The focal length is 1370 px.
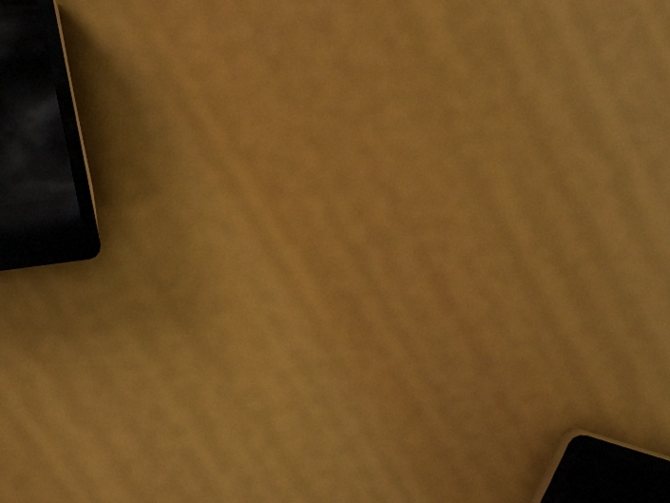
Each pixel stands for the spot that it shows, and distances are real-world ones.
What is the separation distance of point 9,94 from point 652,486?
2.08 inches

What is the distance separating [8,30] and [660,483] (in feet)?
0.182

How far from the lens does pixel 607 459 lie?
0.099 m

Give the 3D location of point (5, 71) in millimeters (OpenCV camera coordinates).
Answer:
(-21, -11, 86)

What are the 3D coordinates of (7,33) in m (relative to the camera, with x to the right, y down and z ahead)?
(-0.021, -0.014, 0.085)

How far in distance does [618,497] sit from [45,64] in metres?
0.051

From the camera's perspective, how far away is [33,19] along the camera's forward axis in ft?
0.277

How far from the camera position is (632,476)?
0.326 ft

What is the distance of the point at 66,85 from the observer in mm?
81

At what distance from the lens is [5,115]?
87 mm

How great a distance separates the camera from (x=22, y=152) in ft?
0.288

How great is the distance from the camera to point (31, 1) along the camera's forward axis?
0.082m

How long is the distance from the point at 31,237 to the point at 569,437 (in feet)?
0.126

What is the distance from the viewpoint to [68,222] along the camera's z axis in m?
0.087

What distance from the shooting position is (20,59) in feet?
0.280

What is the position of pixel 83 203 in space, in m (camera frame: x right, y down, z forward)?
(-0.016, -0.003, 0.084)

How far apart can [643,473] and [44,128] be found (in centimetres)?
4.9
